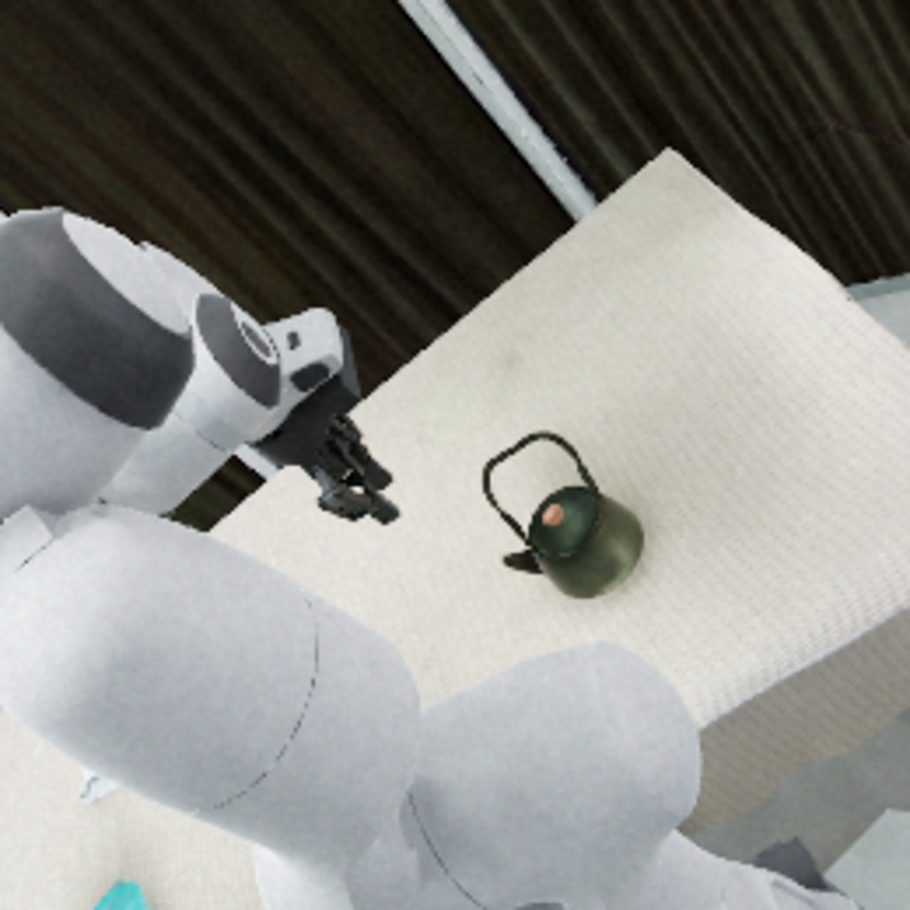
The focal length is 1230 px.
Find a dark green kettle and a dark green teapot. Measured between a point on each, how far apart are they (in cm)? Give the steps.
Dark green kettle: pixel (614, 547), depth ≈ 106.9 cm
Dark green teapot: pixel (551, 530), depth ≈ 108.3 cm
Gap across the image ≈ 5.4 cm
Depth gap = 108.3 − 106.9 = 1.4 cm
Straight-line distance = √(gap across the image² + depth gap²) = √(5.4² + 1.4²) = 5.6 cm
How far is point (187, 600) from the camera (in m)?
0.458
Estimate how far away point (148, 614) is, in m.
0.447
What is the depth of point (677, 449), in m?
1.131
